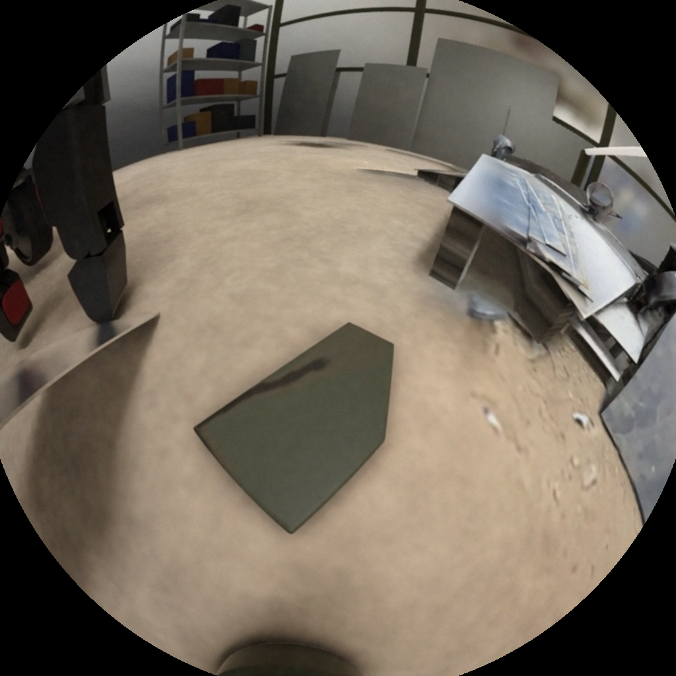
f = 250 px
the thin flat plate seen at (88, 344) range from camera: 6.9 cm
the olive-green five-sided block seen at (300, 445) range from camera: 8.3 cm
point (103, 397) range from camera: 9.0 cm
